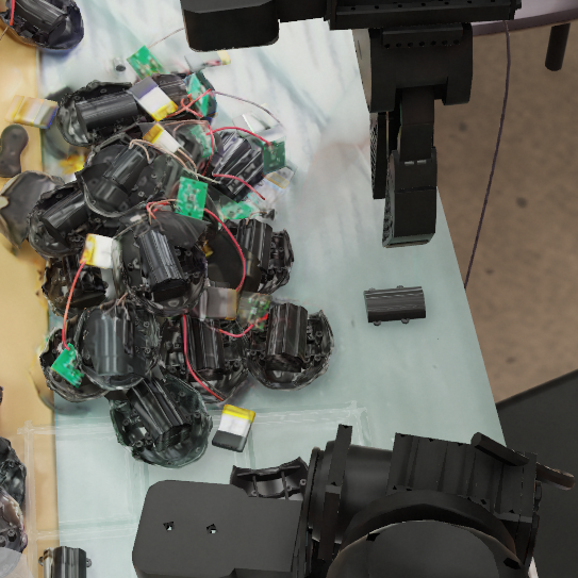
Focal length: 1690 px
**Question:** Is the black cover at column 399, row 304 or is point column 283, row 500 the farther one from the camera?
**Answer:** Probably the black cover at column 399, row 304.

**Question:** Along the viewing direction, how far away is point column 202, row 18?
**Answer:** The camera is 84.7 centimeters from point column 202, row 18.

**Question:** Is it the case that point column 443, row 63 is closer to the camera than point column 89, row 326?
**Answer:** Yep

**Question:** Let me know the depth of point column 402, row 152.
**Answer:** Its depth is about 94.3 centimeters.

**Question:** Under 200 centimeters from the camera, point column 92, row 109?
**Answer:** Yep

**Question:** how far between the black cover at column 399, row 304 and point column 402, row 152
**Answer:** Around 16.4 centimeters, point to point.

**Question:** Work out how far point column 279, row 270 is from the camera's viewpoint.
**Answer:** 109.0 centimeters or so.

